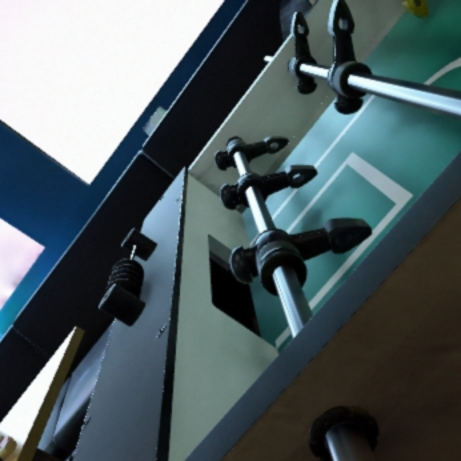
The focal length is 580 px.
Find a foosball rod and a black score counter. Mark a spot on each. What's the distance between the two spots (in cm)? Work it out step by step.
Foosball rod: pixel (267, 260), depth: about 39.4 cm
Black score counter: pixel (125, 303), depth: about 50.5 cm
Difference in the image plane: about 12.6 cm
Depth difference = 50.5 - 39.4 = 11.1 cm
Straight-line distance = sqrt(difference in the image plane^2 + depth difference^2) = sqrt(12.6^2 + 11.1^2) = 16.8 cm
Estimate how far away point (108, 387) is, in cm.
44.7
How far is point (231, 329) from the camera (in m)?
0.485
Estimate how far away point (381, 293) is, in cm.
21.4
